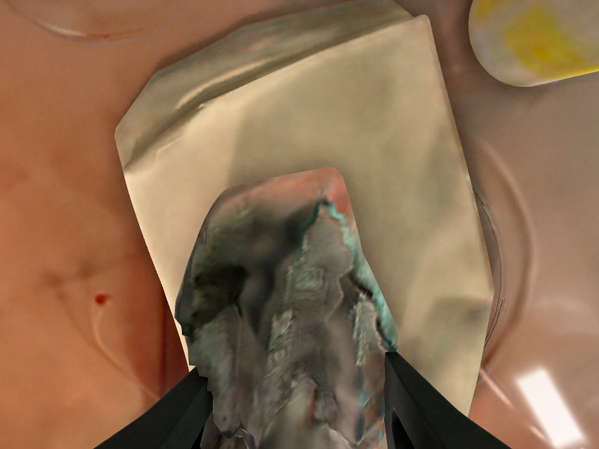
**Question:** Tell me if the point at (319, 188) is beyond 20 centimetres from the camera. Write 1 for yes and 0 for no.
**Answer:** 0

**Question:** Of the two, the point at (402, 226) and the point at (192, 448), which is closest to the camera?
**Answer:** the point at (192, 448)

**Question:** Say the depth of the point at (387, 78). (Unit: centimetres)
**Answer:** about 11.7 centimetres

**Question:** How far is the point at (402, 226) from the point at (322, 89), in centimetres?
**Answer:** about 4.6 centimetres

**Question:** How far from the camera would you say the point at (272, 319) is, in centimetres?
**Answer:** about 9.0 centimetres

